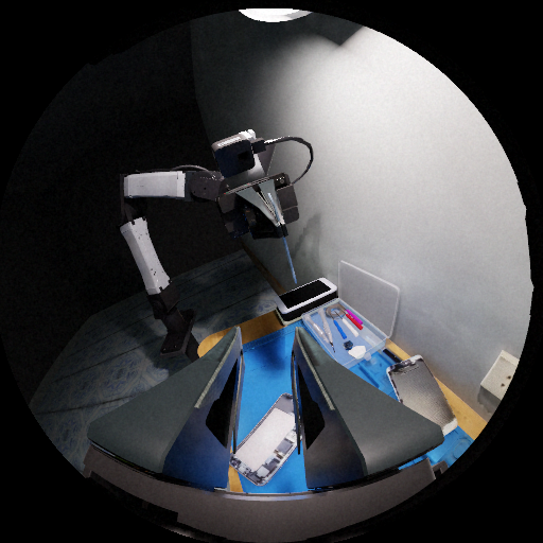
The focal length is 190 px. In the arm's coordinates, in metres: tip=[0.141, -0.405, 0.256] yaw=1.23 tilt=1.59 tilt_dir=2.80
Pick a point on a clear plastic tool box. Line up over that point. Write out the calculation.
Clear plastic tool box: at (379, 325)
Where the gripper would land: (316, 442)
Gap right in the picture ≈ 0.158 m
Gap up in the picture ≈ 0.173 m
Picture right, in the arm's axes = (cos(yaw), sin(yaw)) = (cos(1.23), sin(1.23)) = (0.334, 0.942)
Picture up, in the arm's axes = (-sin(yaw), cos(yaw)) = (-0.942, 0.334)
Move = gap right × picture right + gap up × picture up = 0.158 × (0.334, 0.942) + 0.173 × (-0.942, 0.334) = (-0.110, 0.207) m
Target = tip + move = (0.141, -0.405) + (-0.110, 0.207) = (0.031, -0.198) m
Distance to move = √((-0.110)² + 0.207²) = 0.234 m
Lined up to begin with (within 0.02 m)? 0.234 ≥ 0.02, so no
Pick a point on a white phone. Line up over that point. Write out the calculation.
White phone: at (294, 301)
Where the gripper would land: (316, 442)
Gap right in the picture ≈ 0.007 m (as if seen from straight overhead; perspective puts the point's pixel left of the landing spot)
Gap up in the picture ≈ 0.306 m
Picture right, in the arm's axes = (cos(yaw), sin(yaw)) = (cos(1.23), sin(1.23)) = (0.334, 0.942)
Picture up, in the arm's axes = (-sin(yaw), cos(yaw)) = (-0.942, 0.334)
Move = gap right × picture right + gap up × picture up = 0.007 × (0.334, 0.942) + 0.306 × (-0.942, 0.334) = (-0.286, 0.109) m
Target = tip + move = (0.141, -0.405) + (-0.286, 0.109) = (-0.145, -0.296) m
Distance to move = √((-0.286)² + 0.109²) = 0.306 m
Lined up to begin with (within 0.02 m)? 0.306 ≥ 0.02, so no
